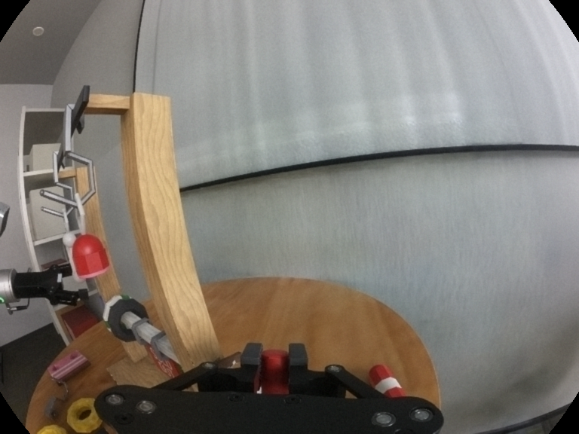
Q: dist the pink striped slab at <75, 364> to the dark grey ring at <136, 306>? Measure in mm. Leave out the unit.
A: 194
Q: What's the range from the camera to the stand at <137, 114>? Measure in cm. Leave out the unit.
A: 10.0
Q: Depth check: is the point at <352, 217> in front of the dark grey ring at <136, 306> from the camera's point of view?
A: nope
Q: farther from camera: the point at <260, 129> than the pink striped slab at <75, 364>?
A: yep
